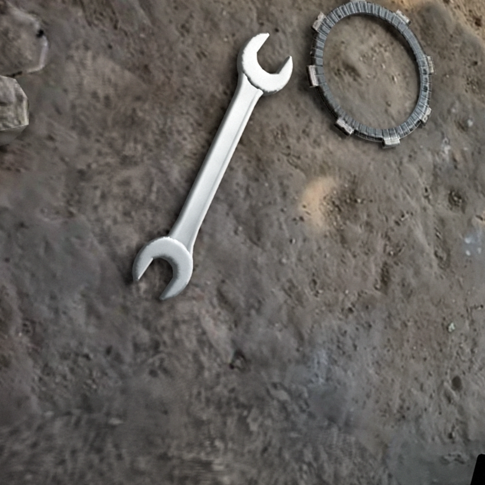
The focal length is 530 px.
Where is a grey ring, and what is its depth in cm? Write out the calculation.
Pixel: (320, 35)
Opposite edges: (334, 8), (406, 135)
Size in the image = sqrt((406 - 334)^2 + (135 - 8)^2) = 146 px
Real size ≈ 11.6 cm
Distance = focal length * real size / size in the image = 530 * 11.6 / 146 = 42.1 cm
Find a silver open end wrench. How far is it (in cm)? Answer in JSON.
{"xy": [243, 104], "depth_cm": 38.2}
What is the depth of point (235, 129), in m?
0.38
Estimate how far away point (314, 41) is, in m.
0.41
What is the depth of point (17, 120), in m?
0.28
